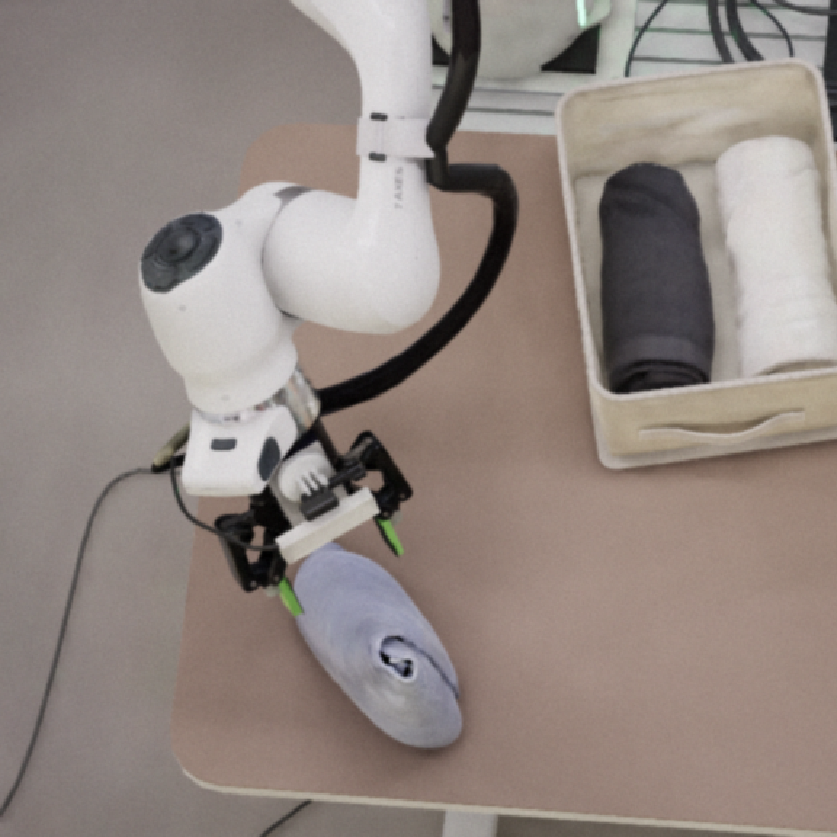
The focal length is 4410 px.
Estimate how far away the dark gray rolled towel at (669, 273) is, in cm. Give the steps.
True span ~ 8.8 cm
Edge pixels: (600, 281), (707, 270)
Apparent span = sqrt((707 - 600)**2 + (281 - 270)**2) = 108 px
Distance = focal length * true span / apparent span = 4410 * 8.8 / 108 = 359.3 cm
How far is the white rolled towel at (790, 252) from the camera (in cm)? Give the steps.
True span ~ 8.1 cm
Edge pixels: (728, 261), (826, 248)
Apparent span = sqrt((826 - 728)**2 + (261 - 248)**2) = 99 px
Distance = focal length * true span / apparent span = 4410 * 8.1 / 99 = 360.8 cm
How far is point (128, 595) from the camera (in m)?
4.570
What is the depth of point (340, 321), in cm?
322.6
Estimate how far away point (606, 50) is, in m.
3.927
